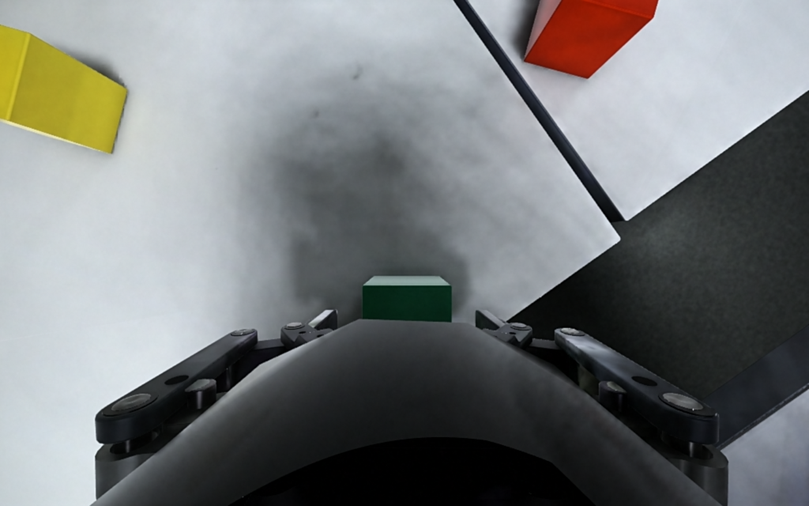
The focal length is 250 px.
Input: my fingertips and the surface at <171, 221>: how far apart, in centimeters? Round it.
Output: 19
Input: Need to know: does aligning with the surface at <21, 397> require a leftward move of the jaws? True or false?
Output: true
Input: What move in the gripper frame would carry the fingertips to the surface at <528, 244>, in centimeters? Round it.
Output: right: 9, up: 5, forward: 2
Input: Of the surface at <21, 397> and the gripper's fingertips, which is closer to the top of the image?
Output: the gripper's fingertips
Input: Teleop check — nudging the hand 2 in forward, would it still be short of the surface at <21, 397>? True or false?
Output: false
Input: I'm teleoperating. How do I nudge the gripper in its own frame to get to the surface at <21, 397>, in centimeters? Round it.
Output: left: 29, down: 6, forward: 2
